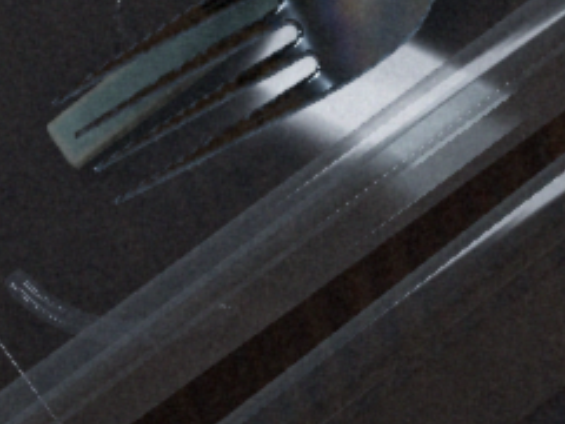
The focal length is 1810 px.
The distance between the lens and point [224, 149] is 29.4 centimeters.
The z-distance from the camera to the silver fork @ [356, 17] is 29.7 centimeters.
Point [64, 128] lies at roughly 30.4 centimeters from the camera.
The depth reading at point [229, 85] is 29.6 centimeters.
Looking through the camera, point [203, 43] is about 30.1 centimeters away.
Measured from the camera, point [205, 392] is 29.9 centimeters away.
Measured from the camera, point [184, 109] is 29.3 centimeters away.
